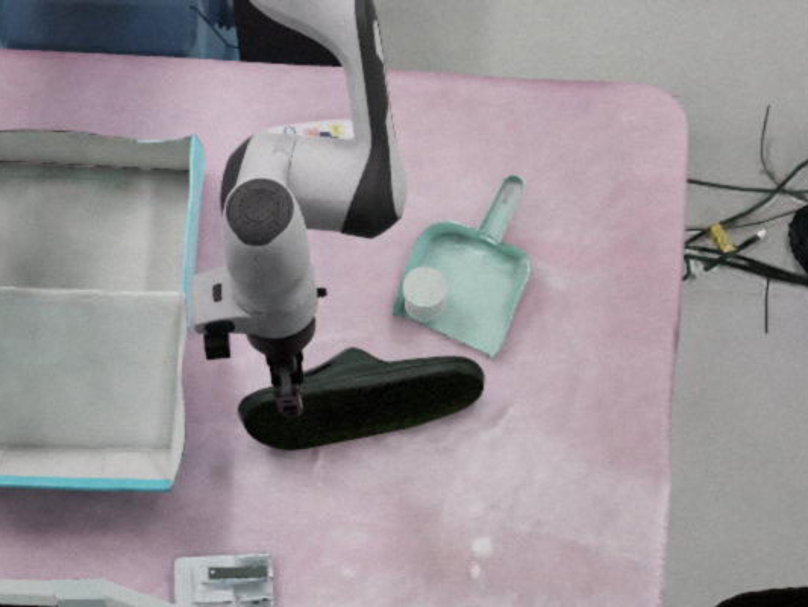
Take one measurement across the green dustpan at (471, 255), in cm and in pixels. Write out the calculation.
True size ≈ 18.2 cm
Edge pixels: (442, 335), (498, 185)
Size in pixels = √((498 − 442)² + (335 − 185)²) = 160 px
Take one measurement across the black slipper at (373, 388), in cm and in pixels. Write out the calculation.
True size ≈ 27.4 cm
Edge pixels: (239, 417), (480, 366)
Size in pixels = √((480 − 239)² + (417 − 366)²) = 246 px
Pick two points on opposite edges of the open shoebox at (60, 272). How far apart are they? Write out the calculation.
True size ≈ 42.3 cm
Edge pixels: (45, 488), (70, 130)
Size in pixels = √((70 − 45)² + (488 − 130)²) = 359 px
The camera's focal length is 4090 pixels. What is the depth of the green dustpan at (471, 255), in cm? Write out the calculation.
Depth = focal length × true size / size in pixels = 4090 × 18.2 / 160 = 465.2 cm
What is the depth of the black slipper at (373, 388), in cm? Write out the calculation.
Depth = focal length × true size / size in pixels = 4090 × 27.4 / 246 = 455.6 cm
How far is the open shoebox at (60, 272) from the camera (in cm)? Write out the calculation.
Depth = focal length × true size / size in pixels = 4090 × 42.3 / 359 = 481.9 cm
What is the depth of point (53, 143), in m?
4.637
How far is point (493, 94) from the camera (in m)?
4.704
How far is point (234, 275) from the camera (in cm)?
414.7
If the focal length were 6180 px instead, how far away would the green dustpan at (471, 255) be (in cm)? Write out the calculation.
Depth = focal length × true size / size in pixels = 6180 × 18.2 / 160 = 703.0 cm
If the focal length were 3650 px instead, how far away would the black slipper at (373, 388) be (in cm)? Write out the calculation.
Depth = focal length × true size / size in pixels = 3650 × 27.4 / 246 = 406.5 cm
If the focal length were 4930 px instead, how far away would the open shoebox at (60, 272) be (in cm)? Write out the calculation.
Depth = focal length × true size / size in pixels = 4930 × 42.3 / 359 = 580.9 cm
